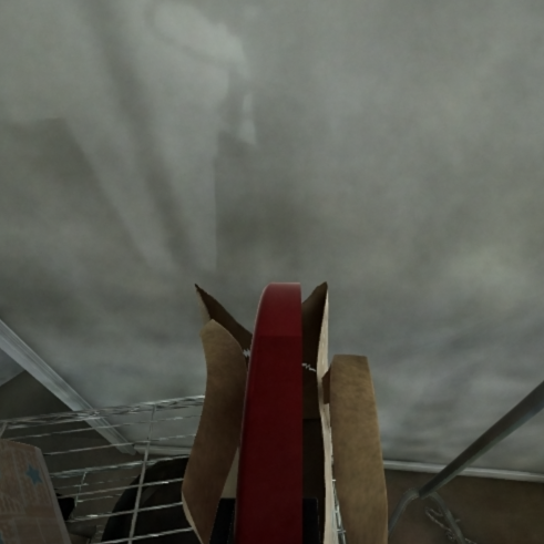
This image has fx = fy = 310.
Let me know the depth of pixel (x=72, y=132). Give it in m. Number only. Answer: 0.430
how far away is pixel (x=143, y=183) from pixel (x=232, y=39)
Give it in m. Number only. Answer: 0.235
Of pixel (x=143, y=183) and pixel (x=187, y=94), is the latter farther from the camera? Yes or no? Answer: No.
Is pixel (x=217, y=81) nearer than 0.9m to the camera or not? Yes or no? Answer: Yes.
